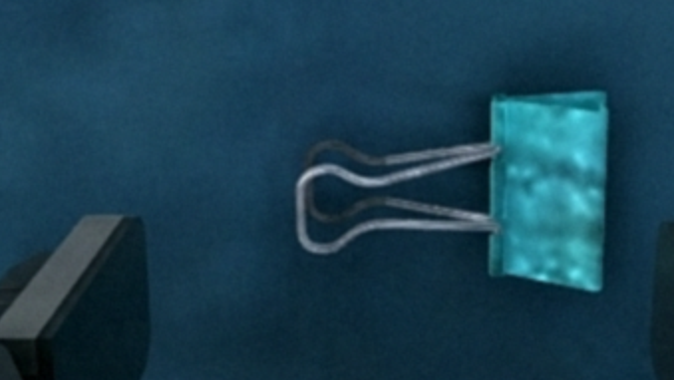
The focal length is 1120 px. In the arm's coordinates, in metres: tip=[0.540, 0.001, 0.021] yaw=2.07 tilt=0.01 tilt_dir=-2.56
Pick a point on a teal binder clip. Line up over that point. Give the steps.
Teal binder clip: pixel (527, 191)
Going straight down, the gripper lands at: (407, 168)
Error right in the picture ≈ 0.020 m
Error up in the picture ≈ -0.002 m
Picture right, in the arm's axes = (cos(yaw), sin(yaw)) = (cos(2.07), sin(2.07)) = (-0.479, 0.878)
Picture up, in the arm's axes = (-sin(yaw), cos(yaw)) = (-0.878, -0.479)
Move = error right * picture right + error up * picture up = 0.020 * (-0.479, 0.878) + (-0.002) * (-0.878, -0.479) = (-0.008, 0.019) m
Goal = tip + move = (0.540, 0.001) + (-0.008, 0.019) = (0.532, 0.020) m
Length of the move = sqrt((-0.008)^2 + 0.019^2) = 0.021 m
Lined up before the move (within 0.02 m)? 0.021 >= 0.02, so no
